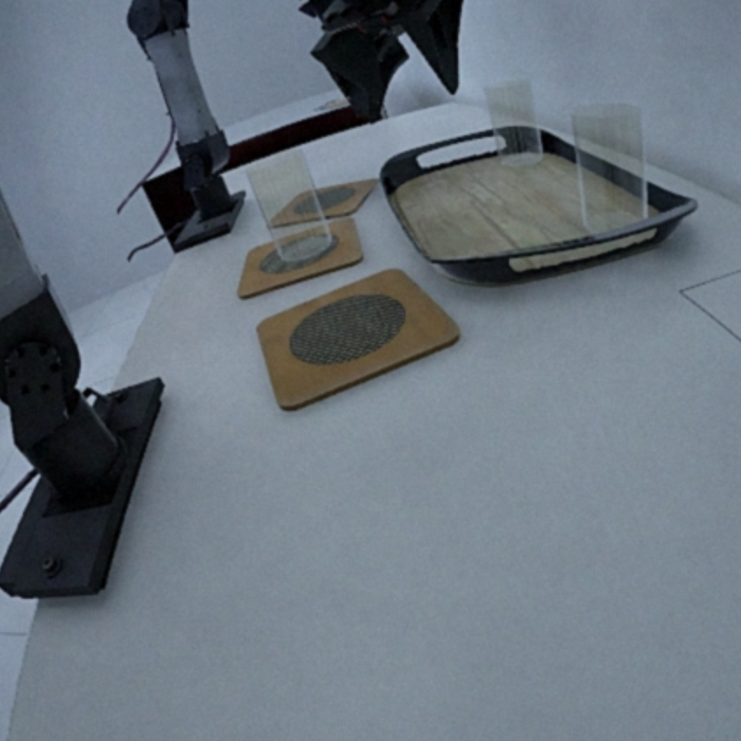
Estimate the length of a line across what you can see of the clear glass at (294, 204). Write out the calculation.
Physical span ≈ 6.4 cm
Opposite edges: (263, 215), (317, 197)
Span in pixels = √((317 − 263)² + (215 − 197)²) = 57 px
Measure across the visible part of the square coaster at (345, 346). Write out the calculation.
Physical span ≈ 14.8 cm
Opposite edges: (267, 370), (433, 301)
Span in pixels = √((433 − 267)² + (370 − 301)²) = 180 px
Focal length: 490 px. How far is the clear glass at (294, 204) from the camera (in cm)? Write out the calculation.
Depth = focal length × physical span / span in pixels = 490 × 6.4 / 57 = 55.0 cm
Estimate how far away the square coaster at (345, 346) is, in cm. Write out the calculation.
Depth = focal length × physical span / span in pixels = 490 × 14.8 / 180 = 40.3 cm
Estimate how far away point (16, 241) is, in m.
0.238
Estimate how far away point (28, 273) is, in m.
0.242
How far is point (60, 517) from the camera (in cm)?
30.2
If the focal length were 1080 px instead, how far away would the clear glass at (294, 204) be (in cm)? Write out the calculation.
Depth = focal length × physical span / span in pixels = 1080 × 6.4 / 57 = 121.3 cm
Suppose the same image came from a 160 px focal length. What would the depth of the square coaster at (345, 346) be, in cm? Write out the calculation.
Depth = focal length × physical span / span in pixels = 160 × 14.8 / 180 = 13.2 cm
